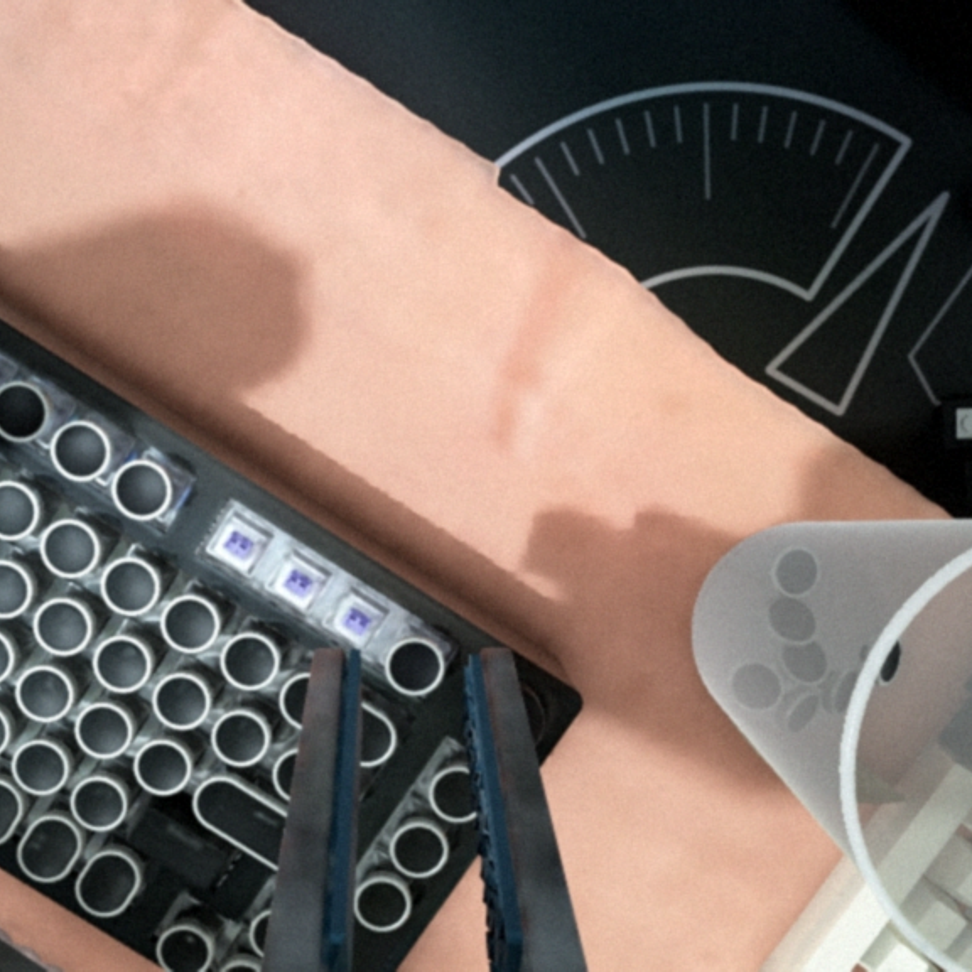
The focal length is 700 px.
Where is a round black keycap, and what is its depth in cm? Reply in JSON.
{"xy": [144, 498], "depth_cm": 18.8}
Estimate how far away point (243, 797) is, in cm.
19.6
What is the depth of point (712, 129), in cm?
21.8
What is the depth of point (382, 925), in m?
0.198
